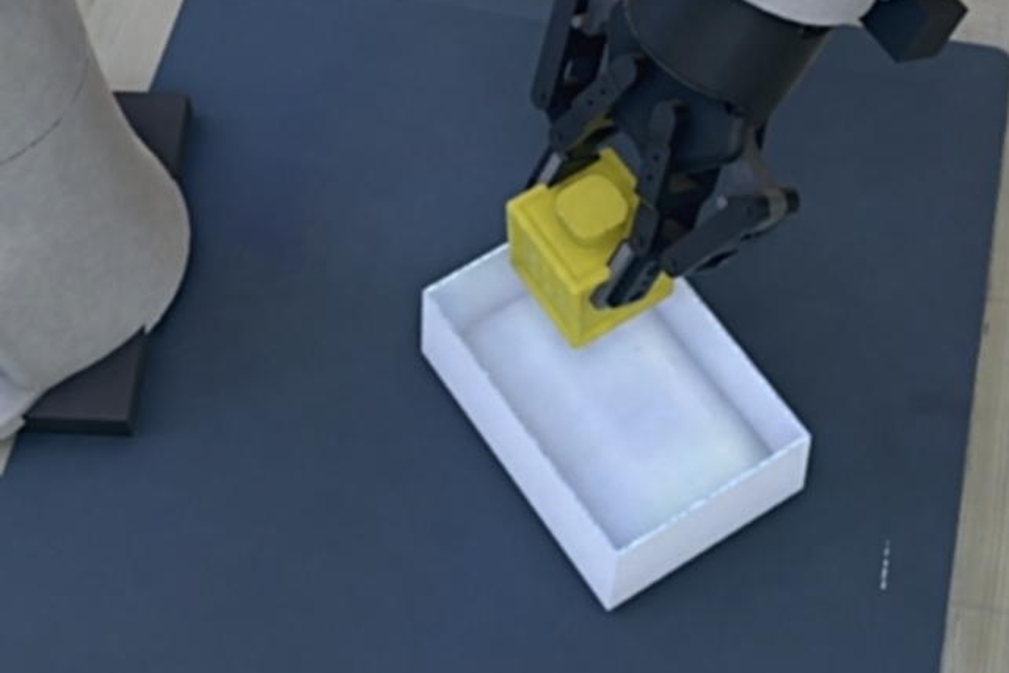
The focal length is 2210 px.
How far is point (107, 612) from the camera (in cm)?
90.3
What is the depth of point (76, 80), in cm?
85.7
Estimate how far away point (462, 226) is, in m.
1.004
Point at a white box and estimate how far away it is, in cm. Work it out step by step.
Location: (619, 410)
Edges: (505, 466), (713, 316)
Apparent size = sqrt((713 - 505)^2 + (466 - 316)^2) = 256 px
Actual size ≈ 10.7 cm
Depth = focal length * actual size / apparent size = 2210 * 10.7 / 256 = 92.4 cm
